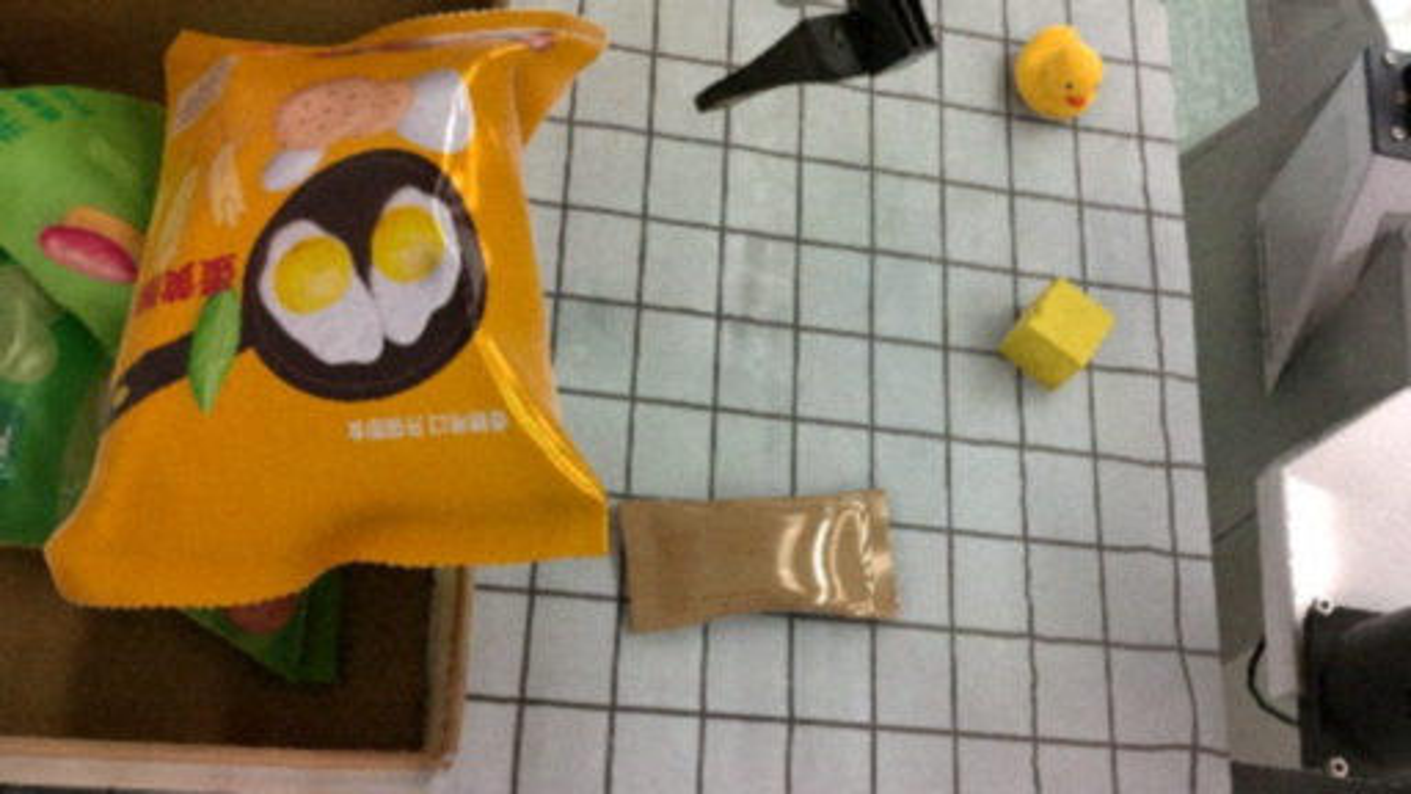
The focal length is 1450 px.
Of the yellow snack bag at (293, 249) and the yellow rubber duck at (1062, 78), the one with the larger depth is the yellow rubber duck.
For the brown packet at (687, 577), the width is 5 cm.
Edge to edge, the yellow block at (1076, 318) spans 4 cm.
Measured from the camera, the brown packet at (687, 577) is 64 cm away.
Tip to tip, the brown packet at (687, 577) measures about 12 cm.
